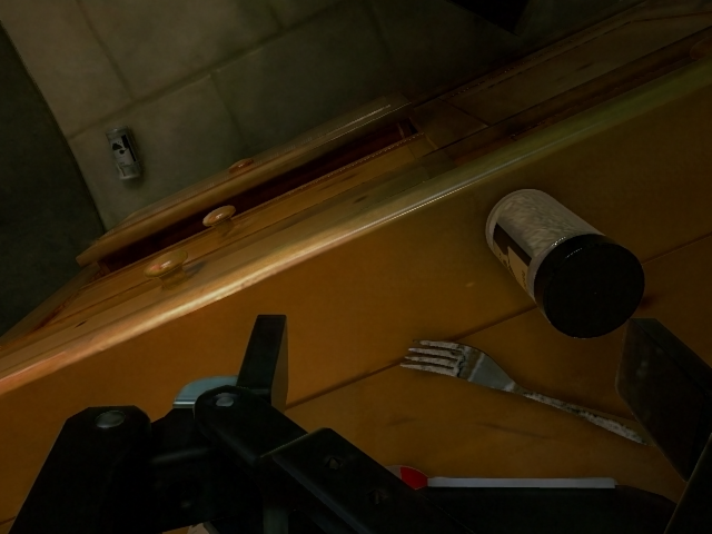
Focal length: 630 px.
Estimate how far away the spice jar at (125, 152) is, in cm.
111.9
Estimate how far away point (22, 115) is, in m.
1.188
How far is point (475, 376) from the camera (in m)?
0.380
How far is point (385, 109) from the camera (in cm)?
87.3
